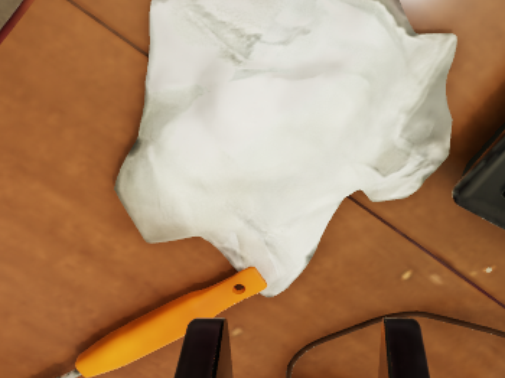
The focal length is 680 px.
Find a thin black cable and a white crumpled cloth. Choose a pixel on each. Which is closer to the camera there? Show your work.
Thin black cable: at (486, 329), depth ≈ 33.1 cm
White crumpled cloth: at (256, 82), depth ≈ 26.4 cm
Depths: 26.4 < 33.1
Closer: white crumpled cloth
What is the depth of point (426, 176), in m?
0.296
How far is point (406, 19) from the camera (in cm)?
26.0
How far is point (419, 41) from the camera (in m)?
0.265
